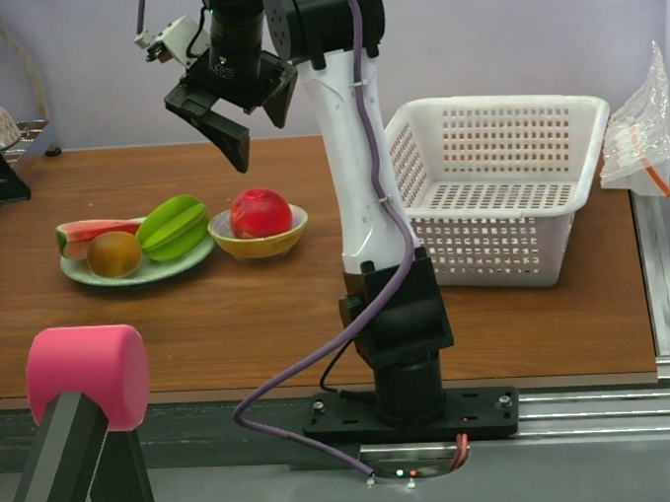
direct distance the clear bag at pixel [632, 159]–the small brown round fruit at pixel [102, 253]	2 ft
shallower of the green star fruit at pixel [170, 230] and the metal dish rack	the green star fruit
lens-to-white plastic basket distance	6 ft
